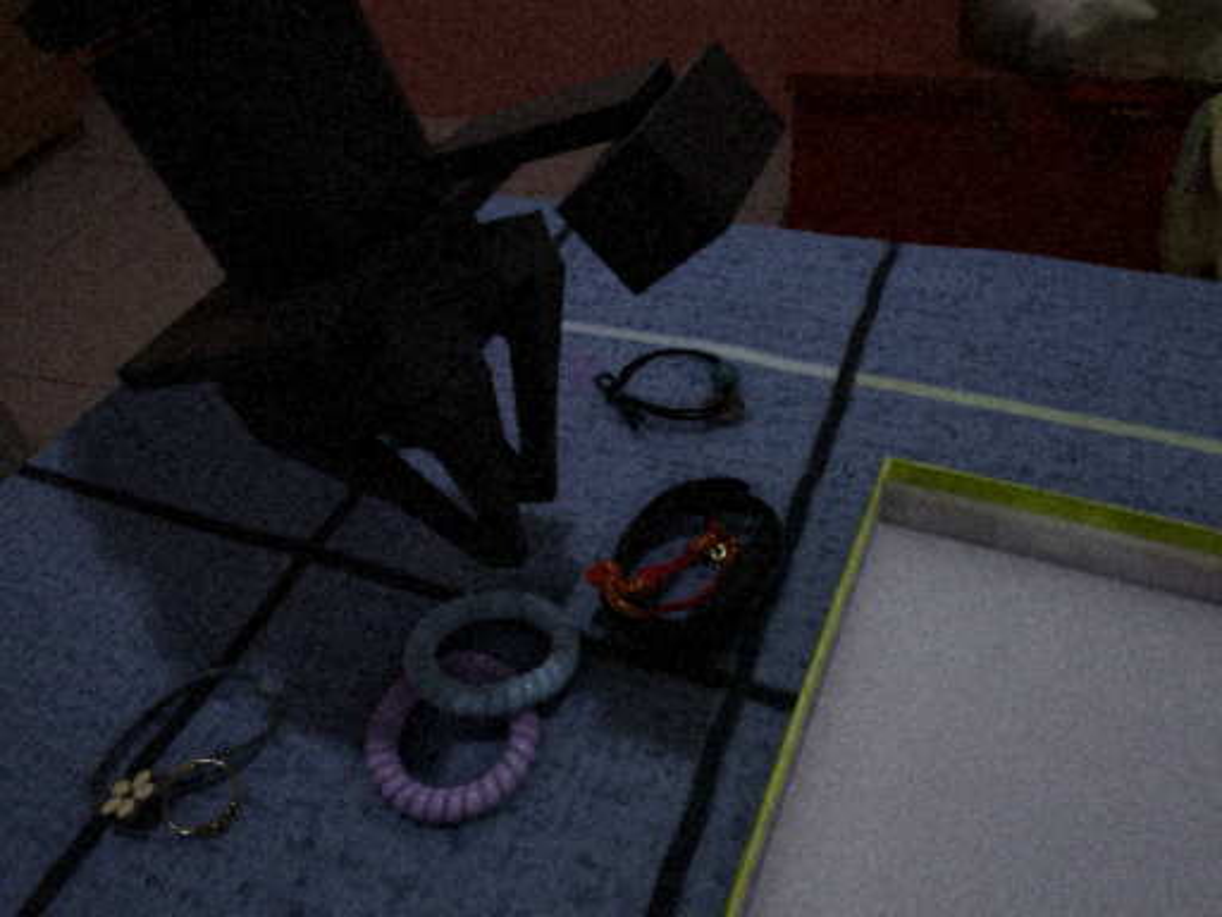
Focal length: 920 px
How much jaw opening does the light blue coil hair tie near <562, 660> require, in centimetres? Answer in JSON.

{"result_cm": 5.5}

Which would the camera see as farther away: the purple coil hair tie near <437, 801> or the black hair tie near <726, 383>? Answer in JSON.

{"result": "black hair tie"}

